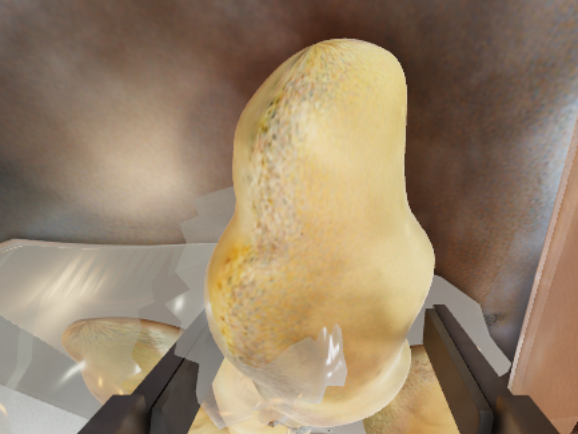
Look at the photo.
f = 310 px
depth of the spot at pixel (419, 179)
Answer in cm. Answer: I'd estimate 10.9 cm.
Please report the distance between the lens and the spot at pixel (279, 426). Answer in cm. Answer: 14.7 cm from the camera.
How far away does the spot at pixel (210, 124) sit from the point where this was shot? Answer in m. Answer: That's 0.107 m.
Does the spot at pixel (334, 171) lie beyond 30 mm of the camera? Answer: yes
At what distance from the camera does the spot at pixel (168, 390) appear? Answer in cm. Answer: I'd say 7.6 cm.
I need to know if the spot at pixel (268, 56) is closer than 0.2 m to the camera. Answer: yes
